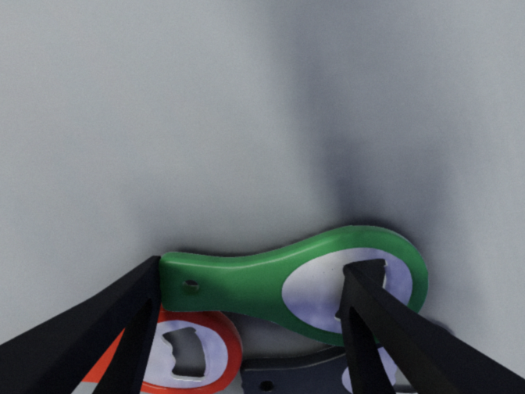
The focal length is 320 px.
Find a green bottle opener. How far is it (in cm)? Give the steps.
Position in the image: (232, 284)
Endpoints: (173, 311), (427, 274)
Size in the image = √((427 - 173)² + (311 - 274)²) = 257 px
Physical size ≈ 9.0 cm
Depth = focal length · physical size / size in the image = 320 · 9.0 / 257 = 11.2 cm
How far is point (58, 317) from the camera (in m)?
0.070
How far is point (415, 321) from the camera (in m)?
0.076
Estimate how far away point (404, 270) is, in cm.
11.1
